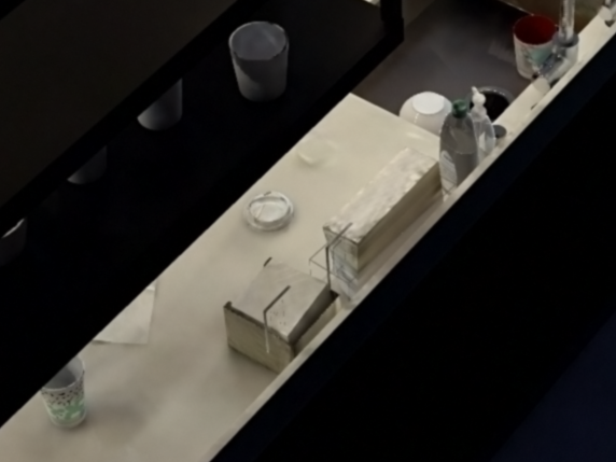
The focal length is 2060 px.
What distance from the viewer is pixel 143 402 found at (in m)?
3.62

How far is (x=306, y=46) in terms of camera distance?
3239 millimetres

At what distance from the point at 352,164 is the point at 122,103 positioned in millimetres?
1300

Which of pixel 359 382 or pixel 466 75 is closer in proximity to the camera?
pixel 359 382

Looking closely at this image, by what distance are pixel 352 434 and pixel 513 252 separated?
53.7 centimetres

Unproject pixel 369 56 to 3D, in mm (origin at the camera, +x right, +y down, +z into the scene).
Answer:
(99, -279, 3288)

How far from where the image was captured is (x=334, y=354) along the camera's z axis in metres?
3.62

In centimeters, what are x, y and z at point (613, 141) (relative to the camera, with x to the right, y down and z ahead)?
(64.0, -18.7, 430.5)

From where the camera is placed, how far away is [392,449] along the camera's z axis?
404.6 centimetres

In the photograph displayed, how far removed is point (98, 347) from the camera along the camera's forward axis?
3.70 metres

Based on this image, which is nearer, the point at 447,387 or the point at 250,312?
the point at 250,312

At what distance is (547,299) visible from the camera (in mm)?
4399

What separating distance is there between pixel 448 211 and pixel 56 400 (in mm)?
789

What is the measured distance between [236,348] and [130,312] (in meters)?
0.22

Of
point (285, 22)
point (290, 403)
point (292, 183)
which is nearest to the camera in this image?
point (285, 22)

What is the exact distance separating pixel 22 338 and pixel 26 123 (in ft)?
1.11

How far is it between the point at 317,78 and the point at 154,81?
0.44 meters

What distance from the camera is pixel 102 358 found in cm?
368.7

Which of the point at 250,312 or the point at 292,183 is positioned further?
the point at 292,183

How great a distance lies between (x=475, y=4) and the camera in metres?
4.52

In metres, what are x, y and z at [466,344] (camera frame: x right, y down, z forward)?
(0.318, 0.226, 4.125)

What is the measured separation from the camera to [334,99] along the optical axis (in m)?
3.23

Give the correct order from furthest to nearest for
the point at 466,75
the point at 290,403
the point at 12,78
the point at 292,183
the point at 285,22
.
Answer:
1. the point at 466,75
2. the point at 292,183
3. the point at 290,403
4. the point at 285,22
5. the point at 12,78
